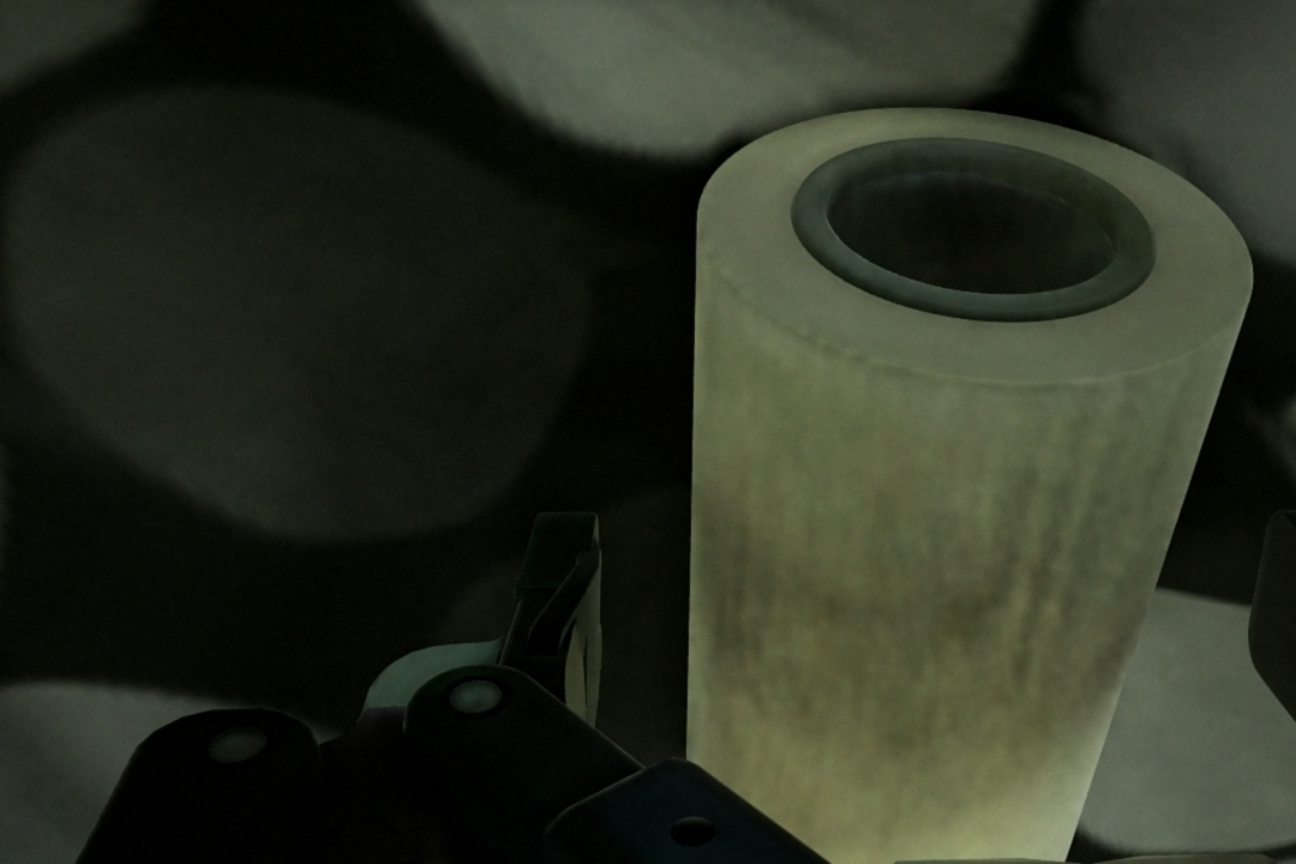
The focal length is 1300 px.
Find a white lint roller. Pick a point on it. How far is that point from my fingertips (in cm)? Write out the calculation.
Where the fingertips would meet: pixel (919, 536), depth ≈ 17.0 cm
White lint roller: pixel (862, 469), depth ≈ 13.1 cm
Forward = object depth − fingertip depth = 13.1 − 17.0 = -3.9 cm
Right of the fingertips ≈ -1.0 cm
Down from the fingertips ≈ -1.0 cm
Distance = √(forward² + right² + down²) = √((-3.9)² + (-1.0)² + (-1.0)²) = 4.1 cm
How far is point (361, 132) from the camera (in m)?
0.147
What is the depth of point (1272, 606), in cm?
15.8
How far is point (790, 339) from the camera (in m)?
0.128
